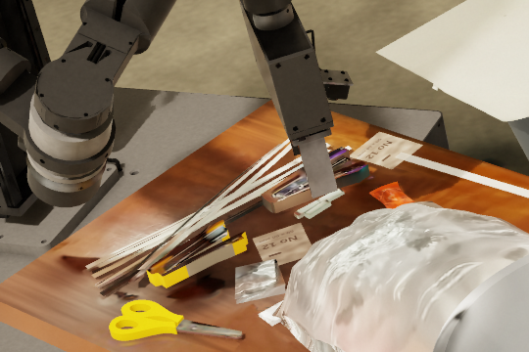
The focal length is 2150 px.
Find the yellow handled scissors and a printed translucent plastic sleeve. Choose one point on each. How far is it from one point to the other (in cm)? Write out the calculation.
Yellow handled scissors: at (153, 323), depth ≈ 201.4 cm
Printed translucent plastic sleeve: at (288, 248), depth ≈ 208.2 cm
Gap across the image ≈ 14.2 cm
Depth gap = 208.2 − 201.4 = 6.8 cm
Distance = √(gap across the image² + depth gap²) = √(14.2² + 6.8²) = 15.7 cm
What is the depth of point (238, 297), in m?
2.026
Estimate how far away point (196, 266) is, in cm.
208.0
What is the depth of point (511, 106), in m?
2.570
